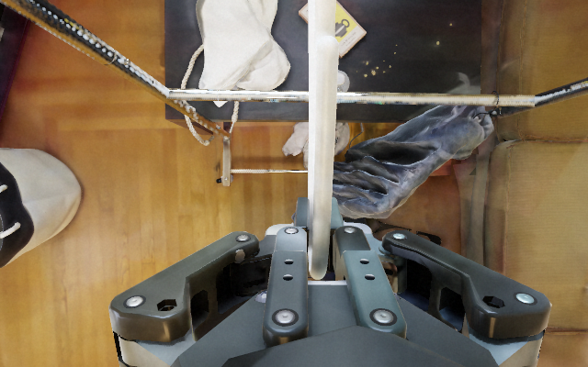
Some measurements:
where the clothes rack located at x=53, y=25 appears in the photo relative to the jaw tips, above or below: above
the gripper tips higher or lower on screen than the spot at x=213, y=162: lower
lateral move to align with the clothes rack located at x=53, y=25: left 241 millimeters
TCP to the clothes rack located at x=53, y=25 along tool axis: 230 millimeters
